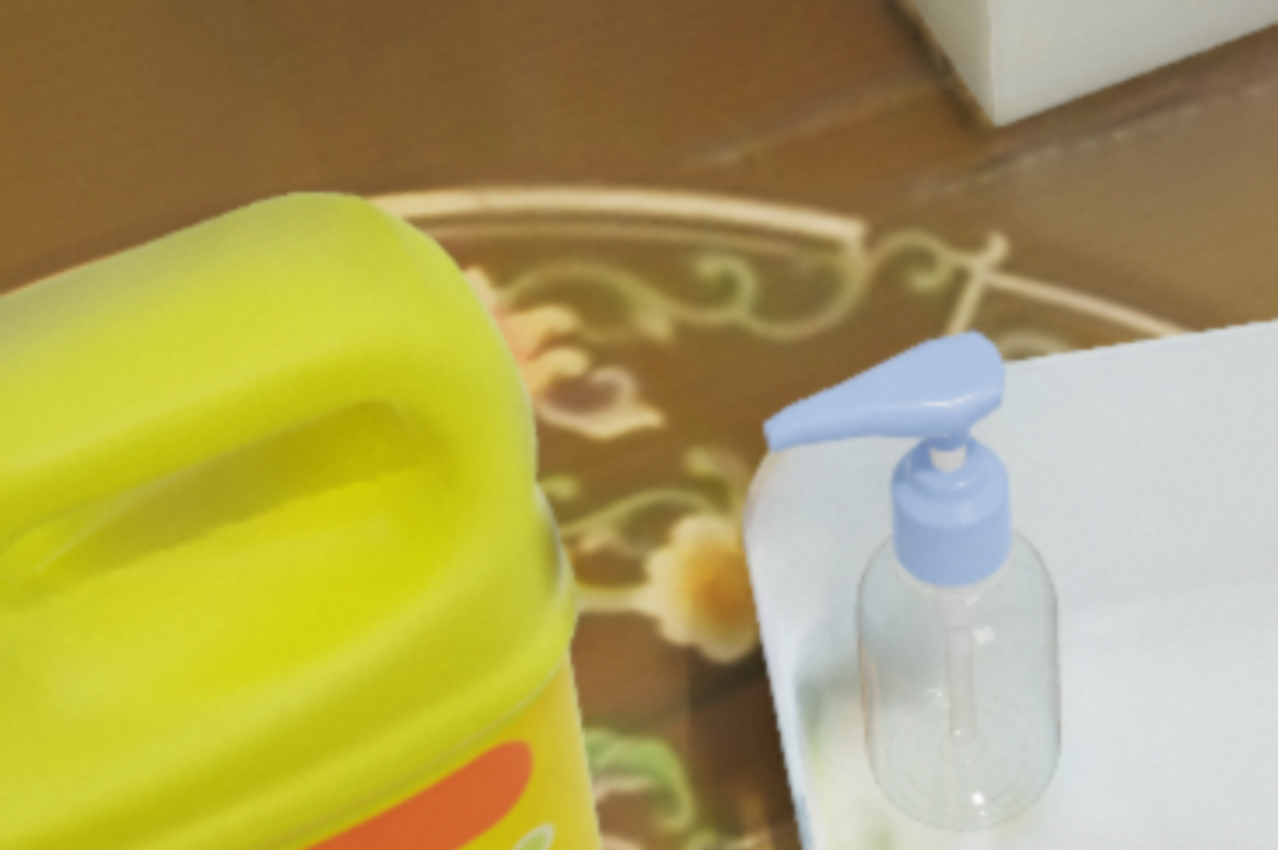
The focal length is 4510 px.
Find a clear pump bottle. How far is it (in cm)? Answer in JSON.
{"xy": [996, 722], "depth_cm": 77.8}
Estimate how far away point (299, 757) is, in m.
0.616
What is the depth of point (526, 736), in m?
0.646
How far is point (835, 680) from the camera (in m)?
0.823
